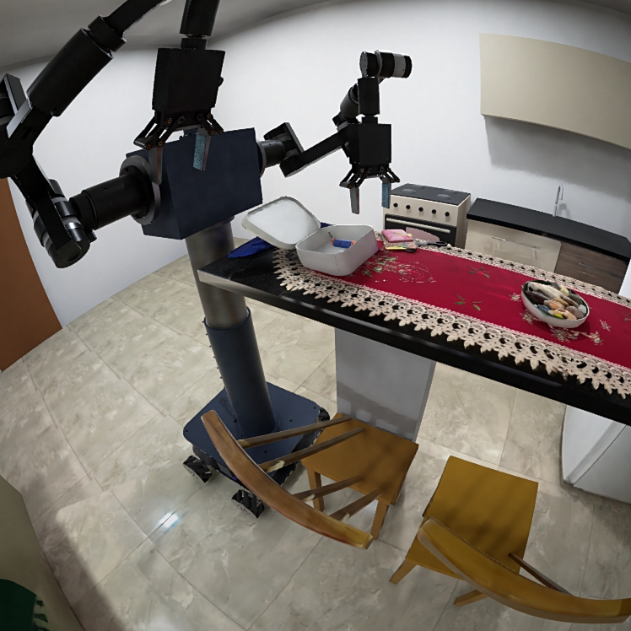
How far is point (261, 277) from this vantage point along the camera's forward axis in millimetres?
668

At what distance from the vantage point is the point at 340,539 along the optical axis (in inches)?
14.24

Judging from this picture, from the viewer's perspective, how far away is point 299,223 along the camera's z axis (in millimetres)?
761

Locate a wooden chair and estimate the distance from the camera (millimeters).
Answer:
[356, 453], 972 millimeters

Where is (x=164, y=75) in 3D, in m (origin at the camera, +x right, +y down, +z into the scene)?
(-0.200, -0.315, 0.310)

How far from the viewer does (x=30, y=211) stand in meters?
0.439

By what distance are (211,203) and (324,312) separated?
41.9cm

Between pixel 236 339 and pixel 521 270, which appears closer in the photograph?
pixel 521 270

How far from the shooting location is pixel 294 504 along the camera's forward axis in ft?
1.353

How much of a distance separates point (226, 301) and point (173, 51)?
0.697 meters

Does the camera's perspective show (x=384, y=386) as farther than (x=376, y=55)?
Yes

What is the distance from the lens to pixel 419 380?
34.34 inches

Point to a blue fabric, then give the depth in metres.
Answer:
[257, 242], 0.818 metres

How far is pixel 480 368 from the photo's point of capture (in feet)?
1.387

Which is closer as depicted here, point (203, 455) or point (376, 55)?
point (376, 55)

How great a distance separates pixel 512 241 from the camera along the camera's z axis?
183.5 cm

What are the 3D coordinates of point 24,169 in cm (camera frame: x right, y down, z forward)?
(-48.5, -24.3, 34.3)

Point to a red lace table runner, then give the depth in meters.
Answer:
[613, 338], 0.409 meters

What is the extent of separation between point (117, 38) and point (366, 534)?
2.295 feet

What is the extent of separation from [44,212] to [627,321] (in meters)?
1.150

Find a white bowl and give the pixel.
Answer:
[558,320]

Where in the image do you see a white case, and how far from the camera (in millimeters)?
(297,223), 758 millimeters
